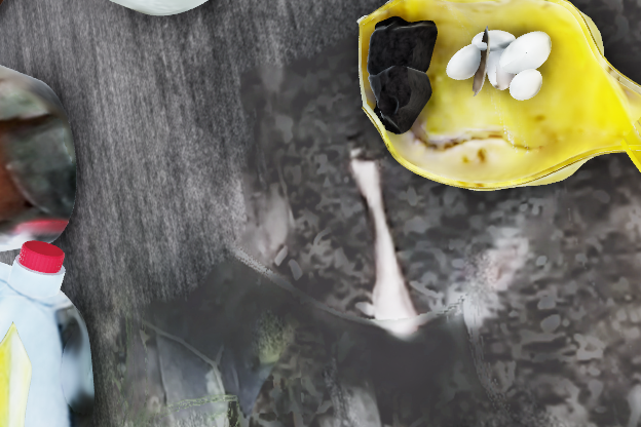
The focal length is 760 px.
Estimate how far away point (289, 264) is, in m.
0.432
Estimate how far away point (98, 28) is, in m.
0.530
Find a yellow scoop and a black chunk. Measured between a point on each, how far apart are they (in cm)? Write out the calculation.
Yellow scoop: at (575, 92), depth ≈ 33.3 cm
Black chunk: at (394, 33), depth ≈ 36.6 cm
Offset across the image ≈ 8.4 cm
Depth offset = 36.6 - 33.3 = 3.3 cm
Distance = √(offset across the image² + depth offset²) = √(8.4² + 3.3²) = 9.0 cm
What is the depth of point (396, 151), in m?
0.363
